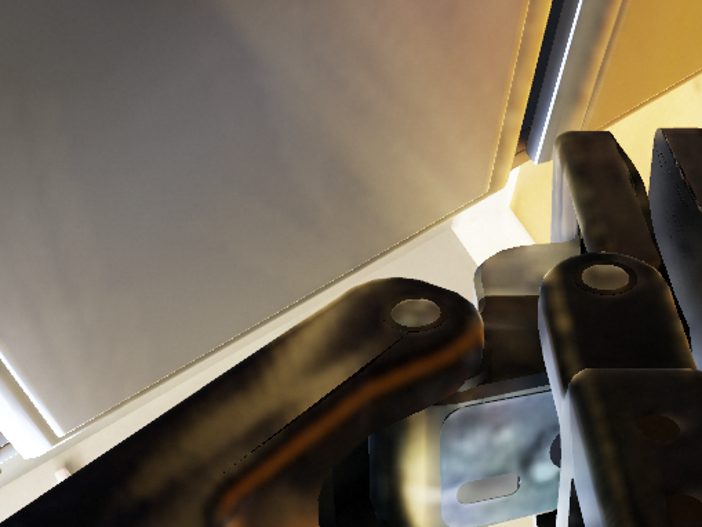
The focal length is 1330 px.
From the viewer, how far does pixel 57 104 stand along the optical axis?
278 mm

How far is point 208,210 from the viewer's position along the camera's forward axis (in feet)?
1.18

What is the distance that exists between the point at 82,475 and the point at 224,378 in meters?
0.01

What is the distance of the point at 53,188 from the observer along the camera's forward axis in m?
0.30

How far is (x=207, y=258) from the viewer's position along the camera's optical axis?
38.6 centimetres

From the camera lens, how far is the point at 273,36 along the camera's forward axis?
302mm

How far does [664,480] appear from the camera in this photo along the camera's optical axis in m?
0.09

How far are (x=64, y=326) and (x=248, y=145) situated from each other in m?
0.08

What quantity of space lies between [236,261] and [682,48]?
18.0cm

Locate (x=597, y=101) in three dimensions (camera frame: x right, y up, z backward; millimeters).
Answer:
(86, 57, -459)

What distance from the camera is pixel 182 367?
1.482ft

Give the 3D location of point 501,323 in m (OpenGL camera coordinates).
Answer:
(0.015, -0.006, -0.128)

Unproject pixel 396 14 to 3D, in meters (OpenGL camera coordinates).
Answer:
(0.011, 0.061, -0.326)

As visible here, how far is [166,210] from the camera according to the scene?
0.35 metres

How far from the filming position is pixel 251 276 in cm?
41.6
